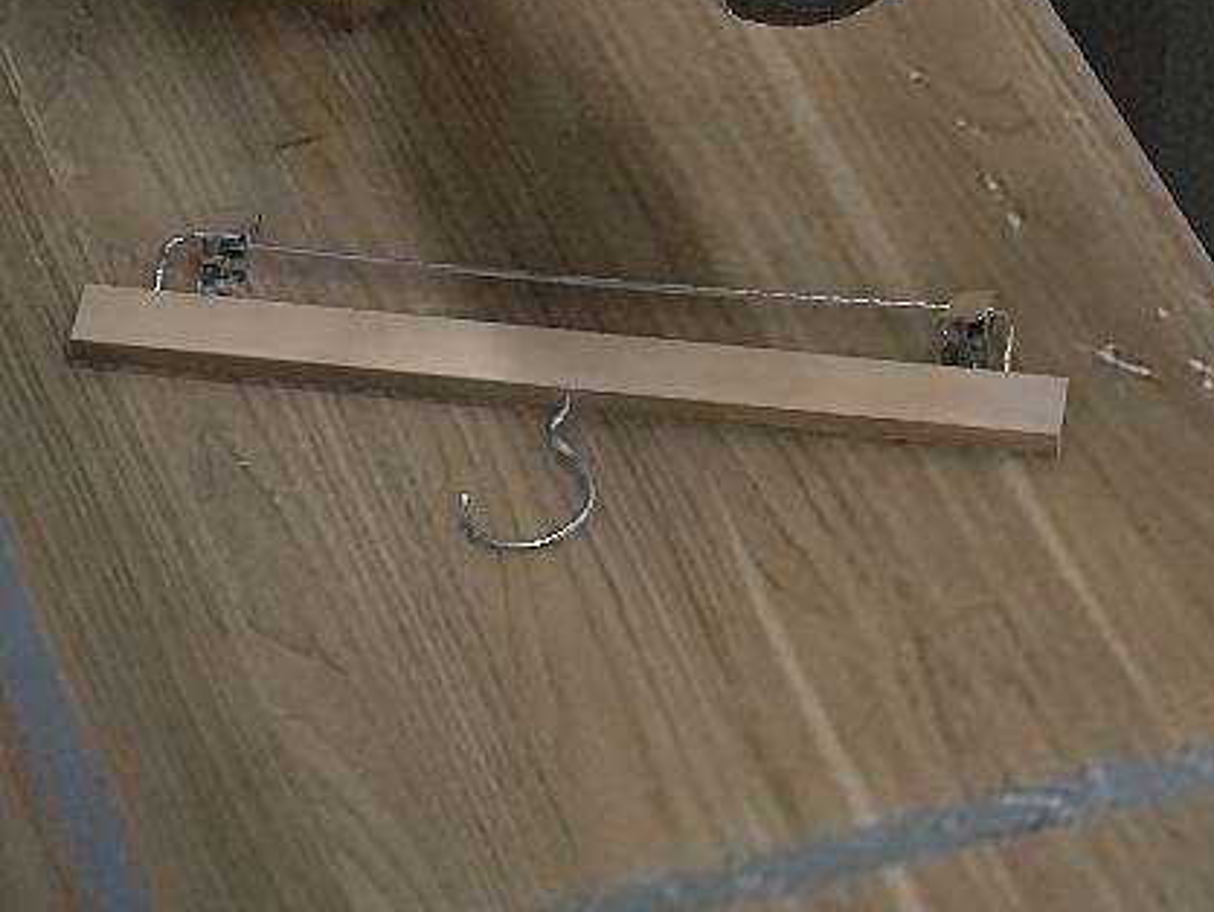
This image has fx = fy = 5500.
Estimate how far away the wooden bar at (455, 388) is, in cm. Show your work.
Actual size ~ 34.5 cm
Edges: (69, 346), (1034, 453)
Size in the image = sqrt((1034 - 69)**2 + (453 - 346)**2) = 971 px
Distance from the camera = focal length * actual size / size in the image = 5500 * 34.5 / 971 = 195.4 cm
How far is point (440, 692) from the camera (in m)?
1.85
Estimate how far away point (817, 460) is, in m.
1.94
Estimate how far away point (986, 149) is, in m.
2.07
